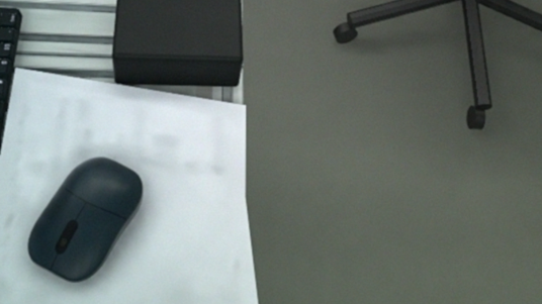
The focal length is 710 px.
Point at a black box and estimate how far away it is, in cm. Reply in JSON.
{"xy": [179, 42], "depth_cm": 66.2}
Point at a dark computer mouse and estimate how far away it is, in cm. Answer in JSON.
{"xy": [103, 203], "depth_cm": 56.4}
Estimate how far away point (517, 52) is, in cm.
180.5
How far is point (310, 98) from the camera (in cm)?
161.0
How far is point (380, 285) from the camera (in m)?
1.398
